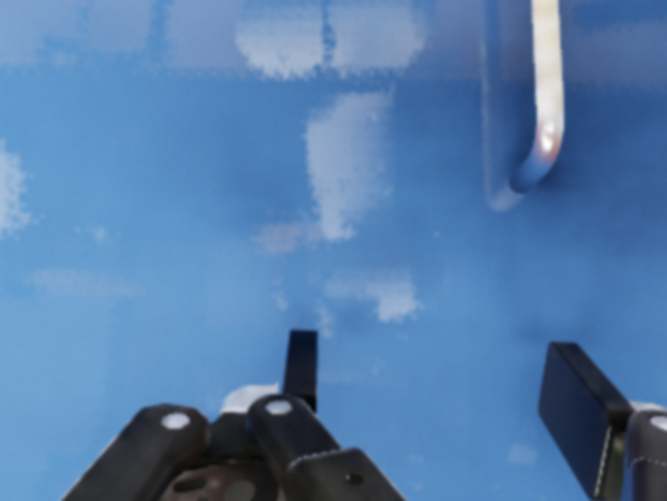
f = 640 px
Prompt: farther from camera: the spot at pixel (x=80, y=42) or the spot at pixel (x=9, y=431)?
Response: the spot at pixel (x=80, y=42)

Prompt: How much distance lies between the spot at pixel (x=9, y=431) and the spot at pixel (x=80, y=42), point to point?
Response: 11.9 centimetres

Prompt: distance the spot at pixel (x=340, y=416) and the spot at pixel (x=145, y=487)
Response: 9.1 centimetres

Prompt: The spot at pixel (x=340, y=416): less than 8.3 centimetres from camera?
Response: no

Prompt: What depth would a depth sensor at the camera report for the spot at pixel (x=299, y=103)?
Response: 20.3 centimetres

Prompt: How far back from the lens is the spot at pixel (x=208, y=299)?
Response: 18.6 centimetres

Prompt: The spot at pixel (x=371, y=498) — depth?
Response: 8.8 centimetres

